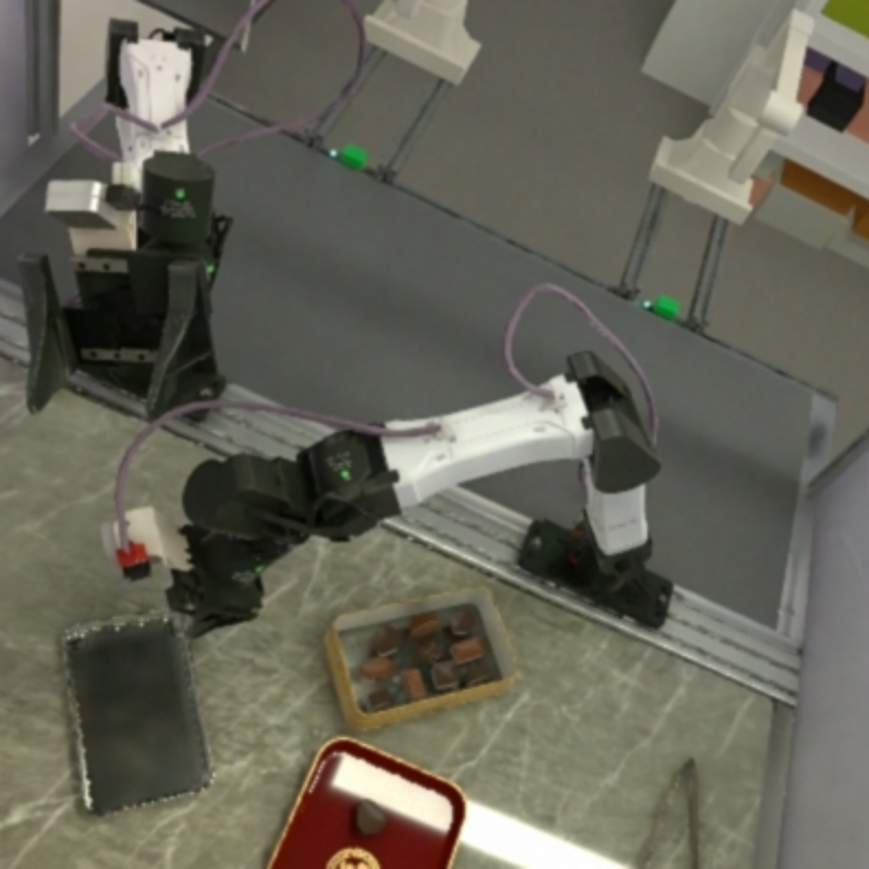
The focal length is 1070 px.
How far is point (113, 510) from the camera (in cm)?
118.4
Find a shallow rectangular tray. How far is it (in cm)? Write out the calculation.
Location: (128, 736)
Edge pixels: (116, 616), (152, 805)
Apparent size = √((152 − 116)² + (805 − 616)²) = 192 px
Real size ≈ 19.6 cm
Depth = focal length × real size ÷ apparent size = 1070 × 19.6 ÷ 192 = 109.2 cm
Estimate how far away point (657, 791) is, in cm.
122.2
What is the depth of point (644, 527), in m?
1.180
